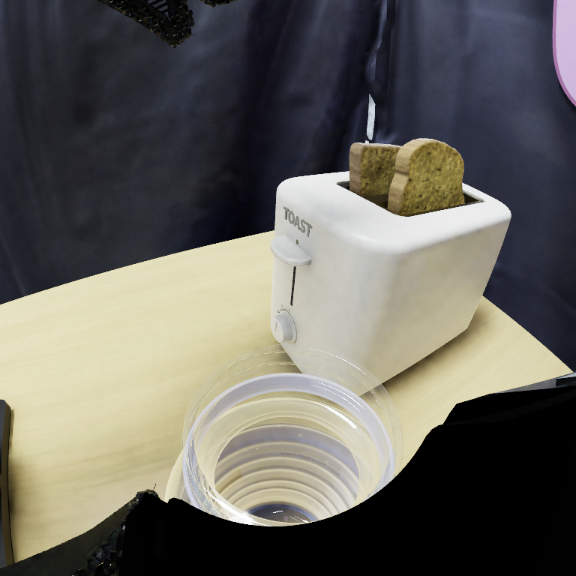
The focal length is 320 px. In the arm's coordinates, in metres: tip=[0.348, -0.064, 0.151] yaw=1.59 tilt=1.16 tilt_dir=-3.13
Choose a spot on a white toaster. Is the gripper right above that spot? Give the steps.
White toaster: pixel (355, 262)
Going straight down, the gripper lands at: (277, 541)
Offset right in the picture ≈ 0.048 m
Offset up in the picture ≈ 0.136 m
Picture right, in the arm's axes = (cos(yaw), sin(yaw)) = (cos(1.59), sin(1.59)) = (-0.019, 1.000)
Picture up, in the arm's axes = (-sin(yaw), cos(yaw)) = (-1.000, -0.019)
Move = offset right · picture right + offset up · picture up = 0.048 · (-0.019, 1.000) + 0.136 · (-1.000, -0.019) = (-0.137, 0.045) m
Target = tip + move = (0.348, -0.064) + (-0.137, 0.045) = (0.211, -0.019) m
Length of the move = √((-0.137)² + 0.045²) = 0.144 m
Lined up (within 0.02 m)? 0.144 ≥ 0.02, so no
